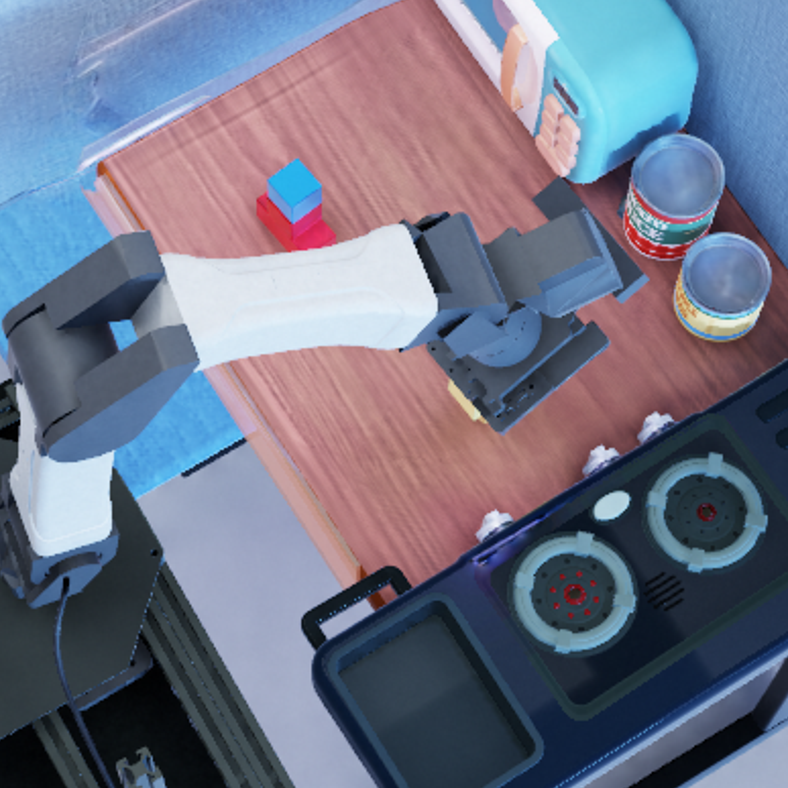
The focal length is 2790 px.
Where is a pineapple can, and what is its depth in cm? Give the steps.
Position in the image: (715, 294)
Edges: (706, 341), (738, 234)
Apparent span = √((738 − 706)² + (341 − 234)²) = 112 px
True span ≈ 8.4 cm
Depth = focal length × true span / apparent span = 2790 × 8.4 / 112 = 209.2 cm
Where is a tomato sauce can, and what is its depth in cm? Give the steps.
Position in the image: (681, 167)
Edges: (651, 256), (691, 136)
Apparent span = √((691 − 651)² + (256 − 136)²) = 126 px
True span ≈ 9.8 cm
Depth = focal length × true span / apparent span = 2790 × 9.8 / 126 = 217.0 cm
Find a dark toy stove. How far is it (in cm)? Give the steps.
Position in the image: (589, 620)
Edges: (572, 485), (711, 704)
Apparent span = √((711 − 572)² + (704 − 485)²) = 259 px
True span ≈ 18.3 cm
Depth = focal length × true span / apparent span = 2790 × 18.3 / 259 = 197.1 cm
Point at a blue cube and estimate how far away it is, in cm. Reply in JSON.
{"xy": [290, 188], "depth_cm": 202.7}
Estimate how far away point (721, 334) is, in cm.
206.2
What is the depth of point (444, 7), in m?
2.152
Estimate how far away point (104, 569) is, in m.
1.996
